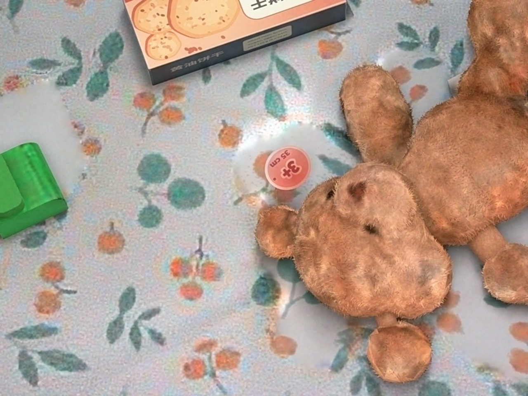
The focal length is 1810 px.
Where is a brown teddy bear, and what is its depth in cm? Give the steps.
Position in the image: (451, 166)
Edge pixels: (390, 73), (390, 381)
Span in the image = 381 - 73 = 308 px
Actual span ≈ 29.2 cm
Distance from the camera = focal length * actual span / span in the image = 1810 * 29.2 / 308 = 171.6 cm
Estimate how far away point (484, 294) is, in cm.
167.3
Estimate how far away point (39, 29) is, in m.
1.776
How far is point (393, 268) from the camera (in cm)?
159.4
